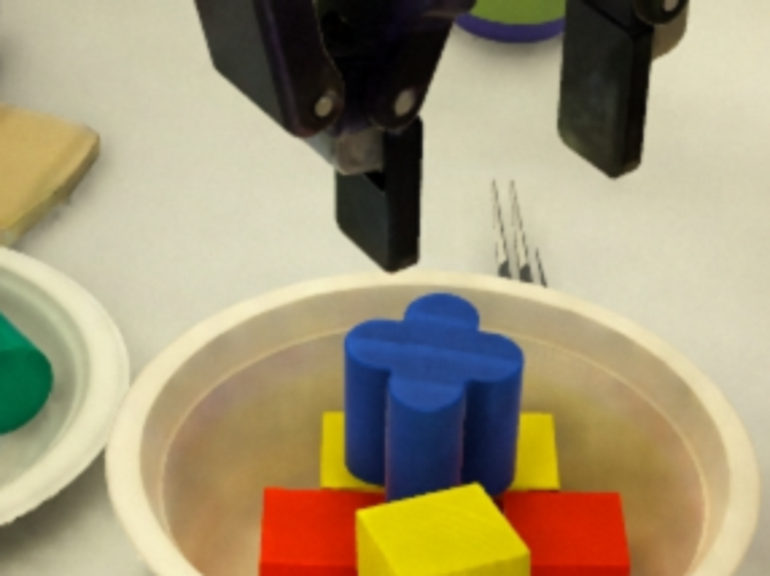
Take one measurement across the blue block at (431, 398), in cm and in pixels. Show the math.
Real size ≈ 4.3 cm
Edges: (345, 398), (522, 398)
Size in pixels = 522 - 345 = 177 px
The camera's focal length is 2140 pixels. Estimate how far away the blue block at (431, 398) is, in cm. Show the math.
Depth = focal length · real size / size in pixels = 2140 · 4.3 / 177 = 52.0 cm
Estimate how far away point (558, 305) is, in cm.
56.3
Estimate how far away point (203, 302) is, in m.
0.650
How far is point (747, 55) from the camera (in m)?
0.811
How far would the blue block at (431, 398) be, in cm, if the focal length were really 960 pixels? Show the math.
Depth = focal length · real size / size in pixels = 960 · 4.3 / 177 = 23.3 cm
